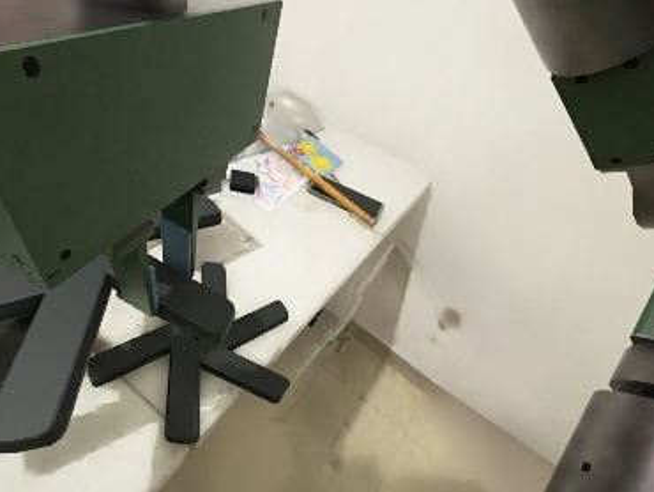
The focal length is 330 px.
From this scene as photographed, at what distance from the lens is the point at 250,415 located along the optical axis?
3.142 feet

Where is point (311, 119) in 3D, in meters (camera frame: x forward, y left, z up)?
(0.988, 0.074, 0.332)

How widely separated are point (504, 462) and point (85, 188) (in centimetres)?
152.4

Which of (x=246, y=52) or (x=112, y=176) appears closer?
(x=112, y=176)

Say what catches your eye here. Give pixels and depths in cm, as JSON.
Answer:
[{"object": "scribbled paper sheet", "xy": [285, 179], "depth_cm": 72.1}]

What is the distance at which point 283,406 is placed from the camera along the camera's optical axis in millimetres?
1022

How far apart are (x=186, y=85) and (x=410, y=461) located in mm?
1259

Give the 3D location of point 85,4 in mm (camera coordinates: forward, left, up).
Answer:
(98, 74, 69)

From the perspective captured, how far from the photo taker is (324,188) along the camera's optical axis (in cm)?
71.6

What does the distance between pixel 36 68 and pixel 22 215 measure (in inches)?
1.47

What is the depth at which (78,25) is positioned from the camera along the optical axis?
8.7cm

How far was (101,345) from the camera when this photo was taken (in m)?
0.329

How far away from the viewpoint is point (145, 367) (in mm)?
330

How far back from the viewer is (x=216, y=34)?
0.448ft

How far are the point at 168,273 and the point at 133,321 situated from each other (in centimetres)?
21.2

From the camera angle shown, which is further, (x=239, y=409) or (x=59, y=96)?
(x=239, y=409)

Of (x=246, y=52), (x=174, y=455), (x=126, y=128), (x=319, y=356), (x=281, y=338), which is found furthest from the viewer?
(x=319, y=356)

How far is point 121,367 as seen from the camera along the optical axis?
12.18 inches
